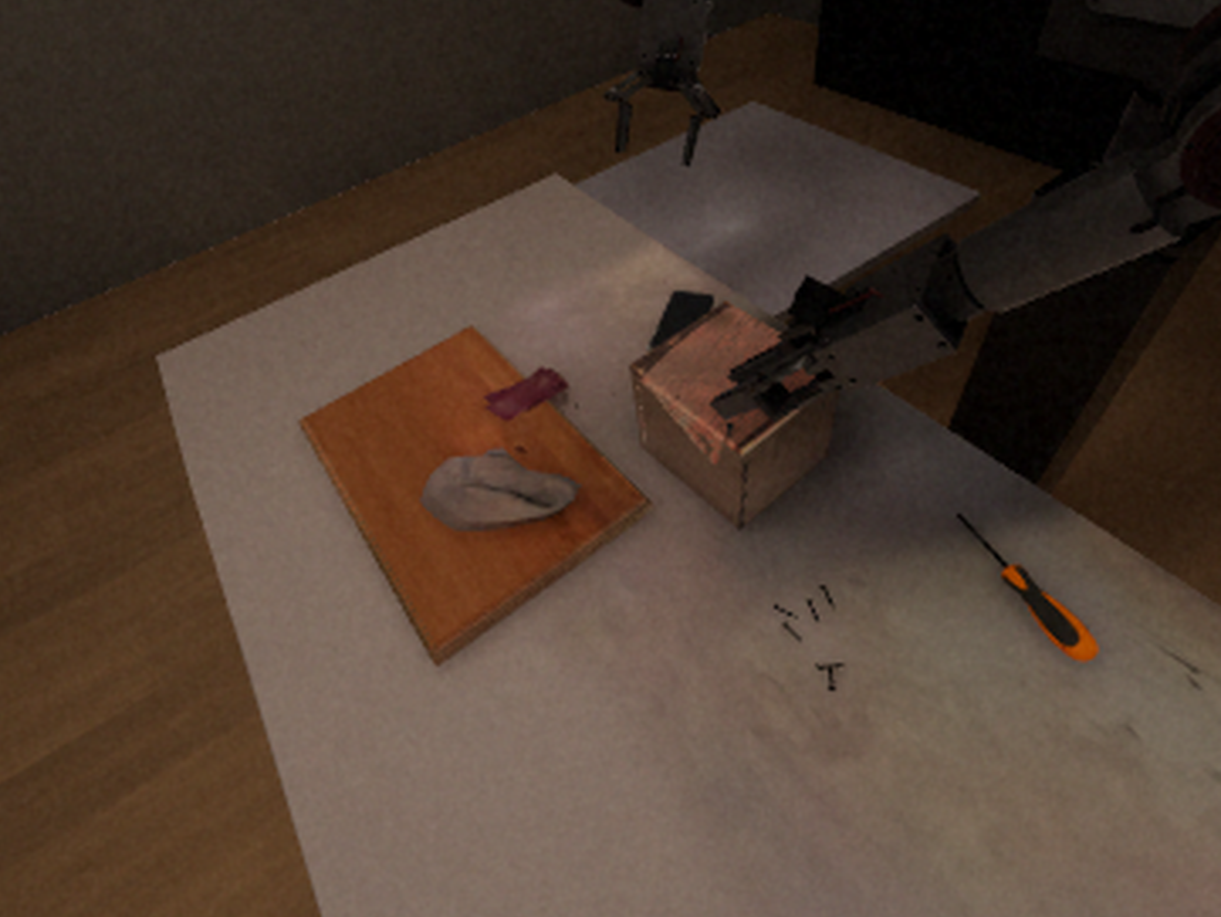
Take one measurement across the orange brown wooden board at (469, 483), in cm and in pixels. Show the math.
Actual size ≈ 28.9 cm
Opposite edges: (365, 544), (574, 424)
Size in the image = √((574 − 365)² + (544 − 424)²) = 241 px
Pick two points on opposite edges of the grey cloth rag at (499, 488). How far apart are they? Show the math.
Actual size ≈ 16.7 cm
Opposite edges: (423, 504), (560, 476)
Size in the image = √((560 − 423)² + (504 − 476)²) = 140 px
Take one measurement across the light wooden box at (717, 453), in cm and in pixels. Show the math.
Actual size ≈ 20.9 cm
Opposite edges: (642, 449), (821, 460)
Size in the image = √((821 − 642)² + (460 − 449)²) = 179 px
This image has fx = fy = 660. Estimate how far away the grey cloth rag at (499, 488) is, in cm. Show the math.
Distance from the camera = focal length × actual size ÷ size in the image = 660 × 16.7 ÷ 140 = 78.7 cm
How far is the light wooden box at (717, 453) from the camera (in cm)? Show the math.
Distance from the camera = focal length × actual size ÷ size in the image = 660 × 20.9 ÷ 179 = 77.1 cm
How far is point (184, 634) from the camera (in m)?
1.50
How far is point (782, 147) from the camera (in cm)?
147.3
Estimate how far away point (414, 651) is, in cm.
69.4
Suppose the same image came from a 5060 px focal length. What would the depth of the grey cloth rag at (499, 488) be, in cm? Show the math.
Distance from the camera = focal length × actual size ÷ size in the image = 5060 × 16.7 ÷ 140 = 603.6 cm
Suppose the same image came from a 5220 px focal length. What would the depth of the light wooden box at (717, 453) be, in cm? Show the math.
Distance from the camera = focal length × actual size ÷ size in the image = 5220 × 20.9 ÷ 179 = 609.5 cm
